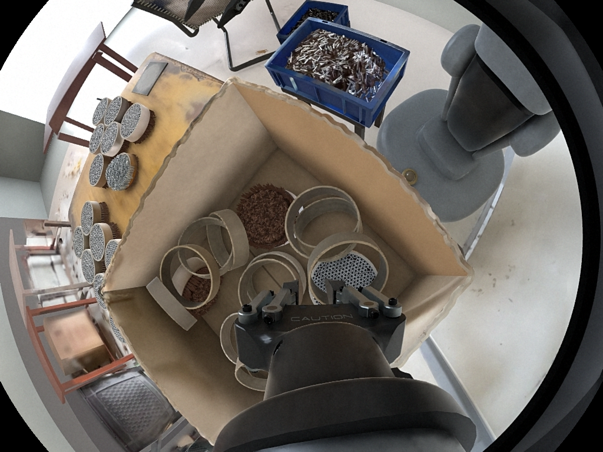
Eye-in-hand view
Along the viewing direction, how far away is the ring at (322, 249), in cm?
23.3
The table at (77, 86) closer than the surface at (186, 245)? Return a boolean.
false
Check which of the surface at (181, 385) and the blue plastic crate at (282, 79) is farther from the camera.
blue plastic crate at (282, 79)
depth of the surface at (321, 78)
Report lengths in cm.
62.5
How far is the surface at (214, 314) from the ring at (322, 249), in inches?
10.6
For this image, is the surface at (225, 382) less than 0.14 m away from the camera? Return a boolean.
false
